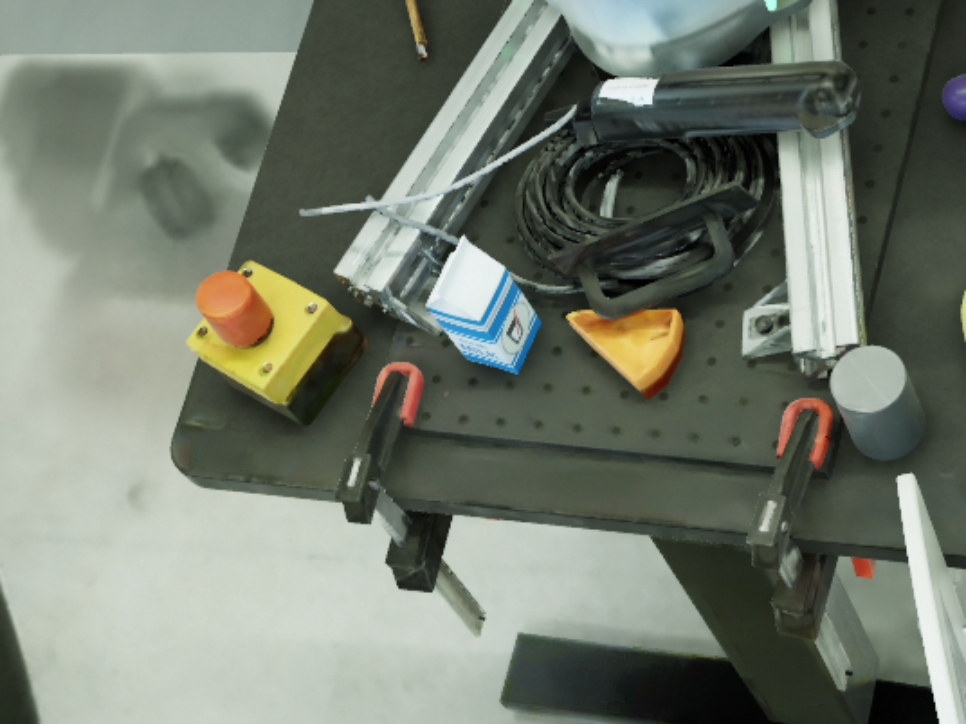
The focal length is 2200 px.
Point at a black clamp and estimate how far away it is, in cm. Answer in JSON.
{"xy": [808, 433], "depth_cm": 128.7}
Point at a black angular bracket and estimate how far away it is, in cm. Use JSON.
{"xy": [570, 263], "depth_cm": 135.1}
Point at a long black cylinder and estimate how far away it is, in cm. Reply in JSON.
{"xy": [754, 107], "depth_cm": 132.7}
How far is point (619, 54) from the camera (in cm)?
137.9
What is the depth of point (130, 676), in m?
2.197
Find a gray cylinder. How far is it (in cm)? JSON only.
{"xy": [878, 397], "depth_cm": 124.3}
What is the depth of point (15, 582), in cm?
228.7
